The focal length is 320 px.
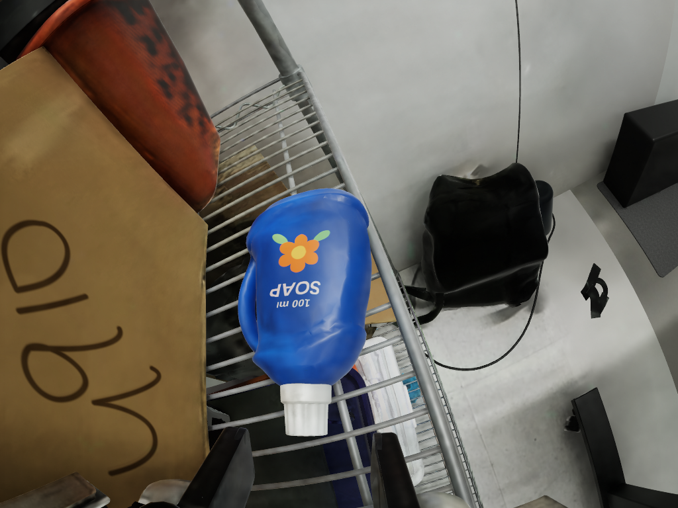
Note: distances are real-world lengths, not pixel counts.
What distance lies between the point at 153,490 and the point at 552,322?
0.948 meters

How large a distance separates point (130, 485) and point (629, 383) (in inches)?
40.34

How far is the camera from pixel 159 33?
204mm

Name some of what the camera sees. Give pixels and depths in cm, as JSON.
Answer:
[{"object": "blue soap bottle", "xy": [316, 305], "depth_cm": 13.4}]

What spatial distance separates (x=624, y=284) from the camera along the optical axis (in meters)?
0.680

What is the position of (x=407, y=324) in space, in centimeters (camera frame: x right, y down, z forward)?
(3.4, 3.5, 15.3)

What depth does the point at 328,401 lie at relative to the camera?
13.2 centimetres

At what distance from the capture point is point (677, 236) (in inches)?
25.20

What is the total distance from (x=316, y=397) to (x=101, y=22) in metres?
0.259

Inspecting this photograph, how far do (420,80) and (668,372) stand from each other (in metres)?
1.019

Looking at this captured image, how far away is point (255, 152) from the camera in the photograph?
0.295m

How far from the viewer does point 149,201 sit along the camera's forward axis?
0.617ft

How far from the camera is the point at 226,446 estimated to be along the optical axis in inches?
2.78

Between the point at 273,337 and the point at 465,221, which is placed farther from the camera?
the point at 465,221

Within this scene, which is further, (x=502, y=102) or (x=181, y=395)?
(x=502, y=102)

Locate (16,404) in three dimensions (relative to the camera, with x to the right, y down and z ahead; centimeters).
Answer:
(-11.4, 5.3, 6.0)

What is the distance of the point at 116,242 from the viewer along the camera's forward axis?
0.145 metres

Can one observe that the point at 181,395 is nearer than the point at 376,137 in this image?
Yes
